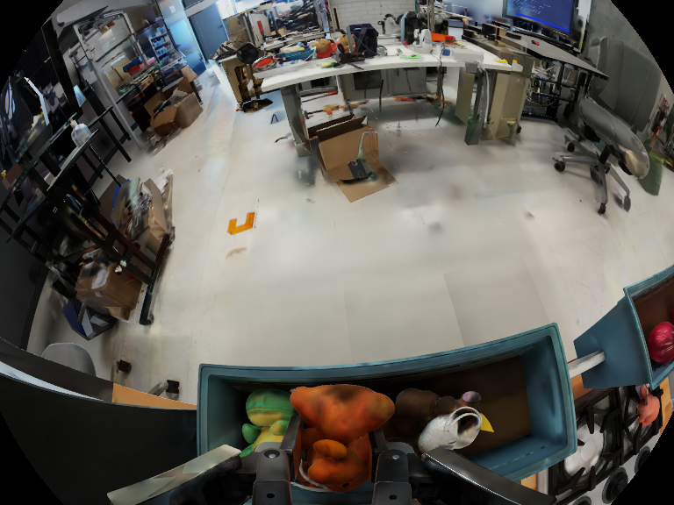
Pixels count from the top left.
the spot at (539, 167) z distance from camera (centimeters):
119.3
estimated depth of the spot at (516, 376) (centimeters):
15.5
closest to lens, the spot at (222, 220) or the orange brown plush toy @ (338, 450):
orange brown plush toy @ (338, 450)
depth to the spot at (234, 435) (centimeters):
15.8
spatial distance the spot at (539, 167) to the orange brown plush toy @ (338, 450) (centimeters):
178.9
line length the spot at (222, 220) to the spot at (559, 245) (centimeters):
176.0
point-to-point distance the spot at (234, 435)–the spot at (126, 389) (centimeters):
35.1
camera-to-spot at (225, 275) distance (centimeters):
111.4
